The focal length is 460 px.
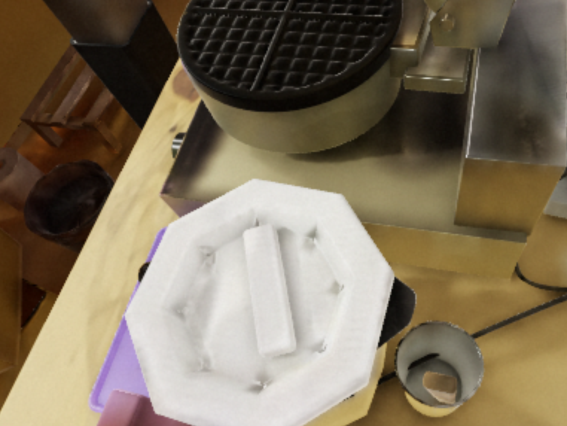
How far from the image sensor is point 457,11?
300 millimetres

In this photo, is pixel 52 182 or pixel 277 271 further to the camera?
pixel 52 182

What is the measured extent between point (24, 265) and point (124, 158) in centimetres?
54.7

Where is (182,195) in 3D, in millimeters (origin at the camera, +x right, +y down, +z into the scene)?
(-90, -15, 440)

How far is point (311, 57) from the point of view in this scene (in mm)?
357

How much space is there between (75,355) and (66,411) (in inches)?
2.15

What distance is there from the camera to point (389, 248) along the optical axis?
16.04 inches

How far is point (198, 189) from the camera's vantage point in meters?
0.438

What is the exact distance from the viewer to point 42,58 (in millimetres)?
2249

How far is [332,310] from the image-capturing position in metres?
0.234

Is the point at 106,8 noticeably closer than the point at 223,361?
No

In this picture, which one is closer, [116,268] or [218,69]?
[218,69]

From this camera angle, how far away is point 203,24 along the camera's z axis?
405mm

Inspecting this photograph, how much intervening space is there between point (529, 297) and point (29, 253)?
190.2 cm

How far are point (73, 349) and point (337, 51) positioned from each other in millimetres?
392

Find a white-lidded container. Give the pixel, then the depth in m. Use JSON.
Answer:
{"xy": [267, 359], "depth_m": 0.230}

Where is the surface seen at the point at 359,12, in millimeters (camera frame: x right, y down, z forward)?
(61, -158, 370)

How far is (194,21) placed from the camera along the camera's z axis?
408mm
